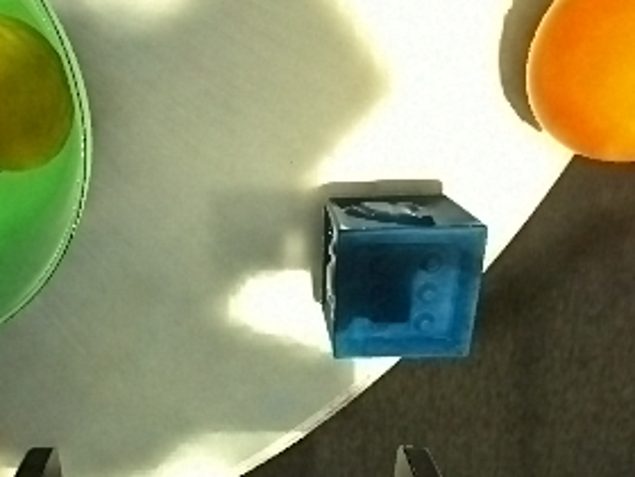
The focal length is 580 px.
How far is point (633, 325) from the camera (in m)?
1.421
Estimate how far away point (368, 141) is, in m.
0.250
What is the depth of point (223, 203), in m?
0.264
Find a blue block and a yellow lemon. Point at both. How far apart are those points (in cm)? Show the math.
Blue block: at (395, 291), depth ≈ 22.5 cm
Yellow lemon: at (14, 73), depth ≈ 18.8 cm
Offset in the image plane ≈ 15.2 cm
Depth offset = 22.5 − 18.8 = 3.7 cm
Straight-line distance = √(offset in the image plane² + depth offset²) = √(15.2² + 3.7²) = 15.6 cm
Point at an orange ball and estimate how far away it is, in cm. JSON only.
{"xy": [611, 96], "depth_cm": 18.3}
